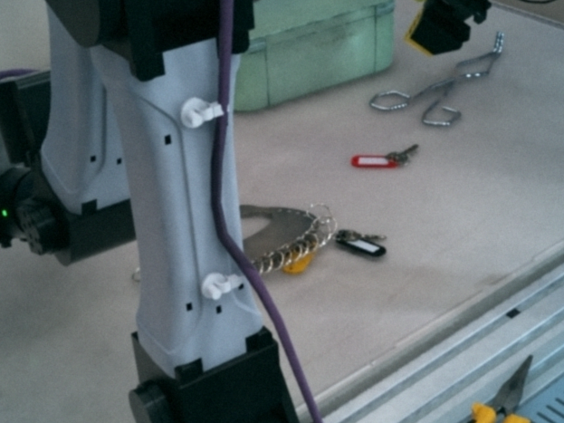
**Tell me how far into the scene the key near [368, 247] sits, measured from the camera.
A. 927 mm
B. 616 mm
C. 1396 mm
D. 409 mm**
A.

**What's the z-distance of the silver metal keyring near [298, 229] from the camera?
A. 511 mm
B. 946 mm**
B.

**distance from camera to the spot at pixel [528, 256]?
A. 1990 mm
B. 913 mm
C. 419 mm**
B.

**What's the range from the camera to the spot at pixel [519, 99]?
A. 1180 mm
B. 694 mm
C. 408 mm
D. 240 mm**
A.

